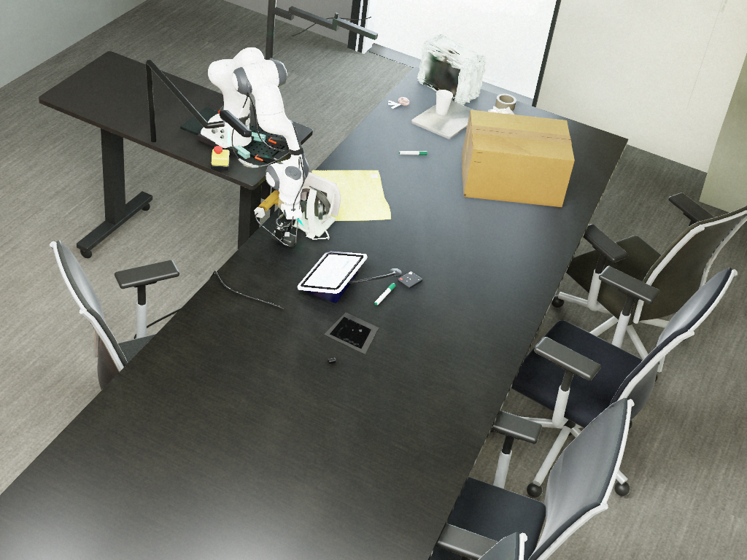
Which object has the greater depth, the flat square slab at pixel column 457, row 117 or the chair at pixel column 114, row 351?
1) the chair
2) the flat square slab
2) the flat square slab
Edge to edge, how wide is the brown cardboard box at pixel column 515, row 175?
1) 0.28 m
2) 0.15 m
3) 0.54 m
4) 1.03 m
3) 0.54 m
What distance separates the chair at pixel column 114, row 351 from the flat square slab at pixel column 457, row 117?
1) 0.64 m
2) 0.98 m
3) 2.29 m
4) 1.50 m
3) 2.29 m
